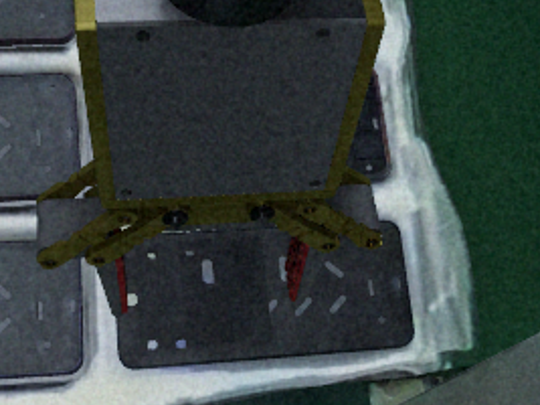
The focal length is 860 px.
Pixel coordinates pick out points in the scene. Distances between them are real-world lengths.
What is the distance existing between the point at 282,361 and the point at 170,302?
0.226 ft

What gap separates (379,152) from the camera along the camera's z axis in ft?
1.691

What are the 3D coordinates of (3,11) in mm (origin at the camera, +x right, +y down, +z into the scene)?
(-154, -109, 519)

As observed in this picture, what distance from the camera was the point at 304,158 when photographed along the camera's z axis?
1.041 ft

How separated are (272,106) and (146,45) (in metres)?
0.049

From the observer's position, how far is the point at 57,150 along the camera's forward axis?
49.1 cm

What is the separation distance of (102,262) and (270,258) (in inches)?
5.29

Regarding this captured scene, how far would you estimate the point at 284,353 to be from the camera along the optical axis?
18.21 inches

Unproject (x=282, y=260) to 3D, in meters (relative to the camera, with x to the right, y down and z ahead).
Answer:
(0.007, 0.033, 0.490)

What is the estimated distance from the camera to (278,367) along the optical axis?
45.7cm

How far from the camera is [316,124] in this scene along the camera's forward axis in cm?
30.2

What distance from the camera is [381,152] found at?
0.516m

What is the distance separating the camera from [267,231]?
0.487 metres

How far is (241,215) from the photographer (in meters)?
0.359

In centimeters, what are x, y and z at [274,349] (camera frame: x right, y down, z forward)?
(0.2, 8.0, 46.3)
